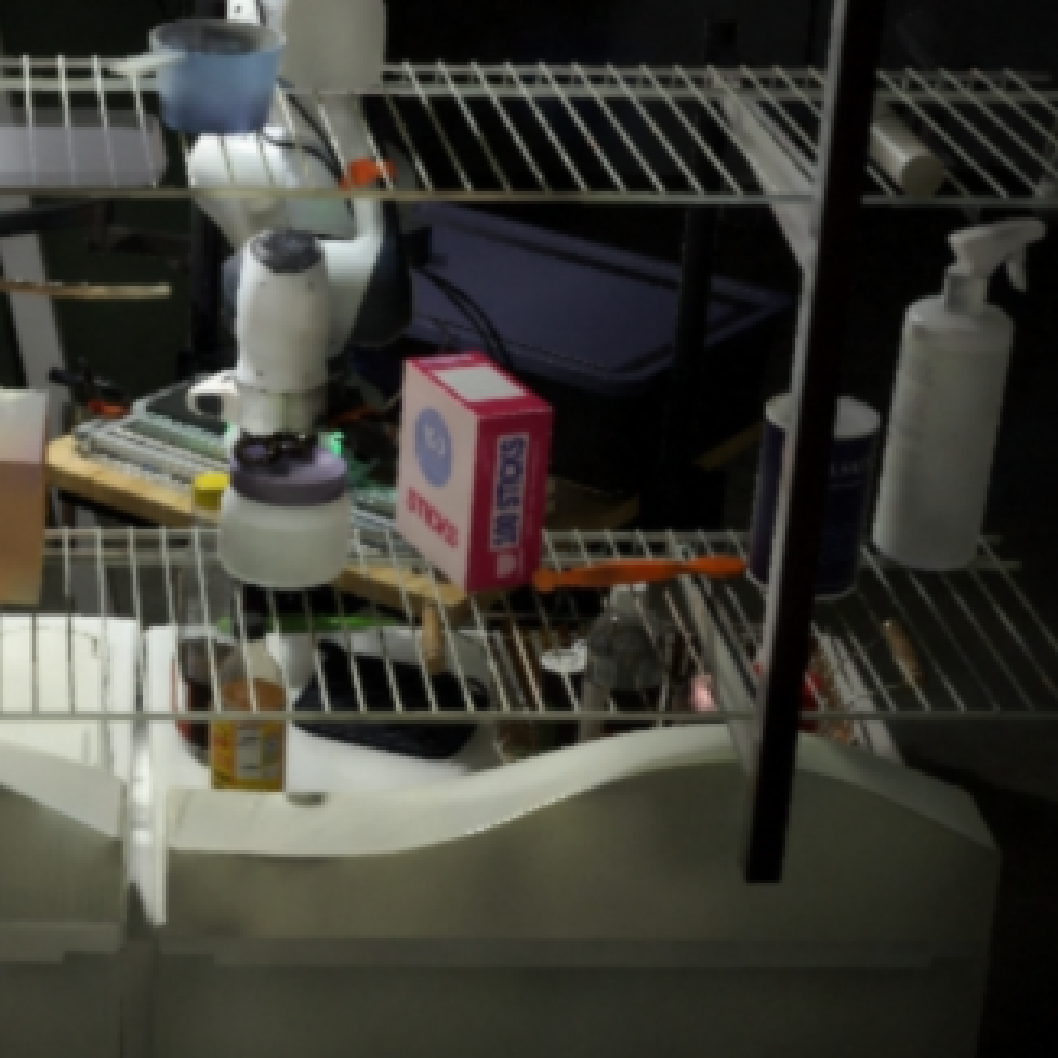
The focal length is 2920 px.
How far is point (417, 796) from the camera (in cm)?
237.6
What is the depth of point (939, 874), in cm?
233.8
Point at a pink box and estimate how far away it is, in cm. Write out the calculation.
Position in the image: (465, 524)
Opposite edges: (465, 593), (481, 354)
Apparent size = sqrt((481 - 465)^2 + (593 - 354)^2) = 240 px
Actual size: about 18.7 cm
Distance = focal length * actual size / apparent size = 2920 * 18.7 / 240 = 227.5 cm
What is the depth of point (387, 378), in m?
3.499
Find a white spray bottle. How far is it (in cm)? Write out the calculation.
Position in the image: (965, 358)
Opposite edges: (912, 567), (985, 224)
Apparent size = sqrt((985 - 912)^2 + (567 - 224)^2) = 351 px
Actual size: about 27.4 cm
Distance = focal length * actual size / apparent size = 2920 * 27.4 / 351 = 227.9 cm
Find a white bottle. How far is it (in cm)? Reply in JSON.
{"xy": [322, 21], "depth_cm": 204.3}
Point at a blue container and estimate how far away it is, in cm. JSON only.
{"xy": [212, 95], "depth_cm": 194.0}
